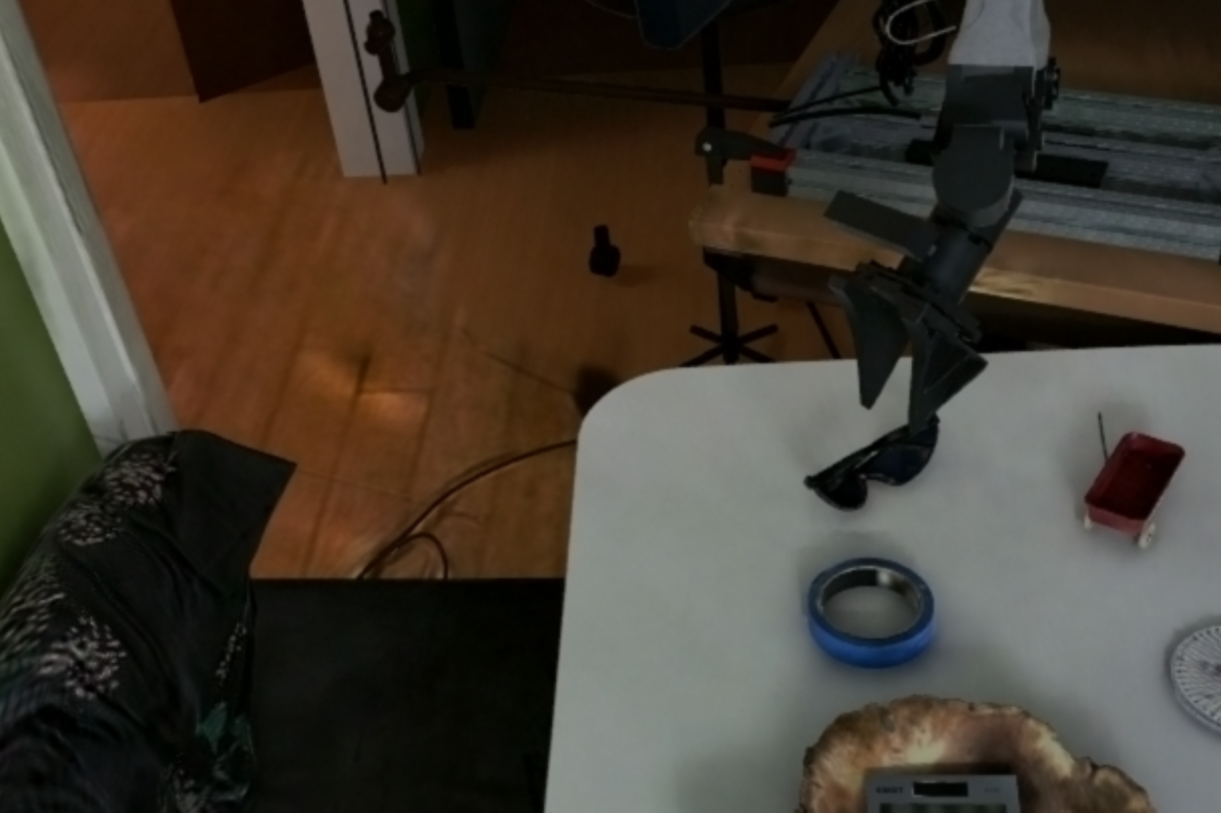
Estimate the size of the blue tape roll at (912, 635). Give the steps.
Real span ≈ 9.5 cm
Edge pixels: (807, 613), (933, 613)
Apparent span = 933 - 807 = 126 px
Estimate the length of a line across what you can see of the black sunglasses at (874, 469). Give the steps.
Real span ≈ 11.8 cm
Edge pixels: (821, 498), (937, 437)
Apparent span = sqrt((937 - 821)^2 + (498 - 437)^2) = 131 px
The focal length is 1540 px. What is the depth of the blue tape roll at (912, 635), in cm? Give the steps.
Depth = focal length * real span / apparent span = 1540 * 9.5 / 126 = 116.1 cm
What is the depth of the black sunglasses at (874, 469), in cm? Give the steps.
Depth = focal length * real span / apparent span = 1540 * 11.8 / 131 = 138.7 cm
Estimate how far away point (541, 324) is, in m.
2.82
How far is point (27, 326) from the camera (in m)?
1.58
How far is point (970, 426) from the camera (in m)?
1.37
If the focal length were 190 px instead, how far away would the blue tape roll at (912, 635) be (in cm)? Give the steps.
Depth = focal length * real span / apparent span = 190 * 9.5 / 126 = 14.3 cm
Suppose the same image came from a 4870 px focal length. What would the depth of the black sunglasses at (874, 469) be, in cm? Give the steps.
Depth = focal length * real span / apparent span = 4870 * 11.8 / 131 = 438.7 cm
